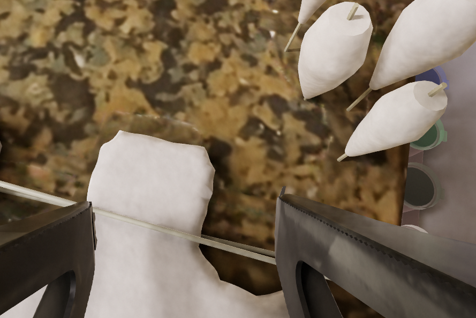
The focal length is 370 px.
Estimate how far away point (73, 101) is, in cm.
15.2
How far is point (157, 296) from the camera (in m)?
0.110
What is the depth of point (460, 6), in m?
0.094
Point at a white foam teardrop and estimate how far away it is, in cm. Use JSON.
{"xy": [418, 106], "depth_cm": 9.8}
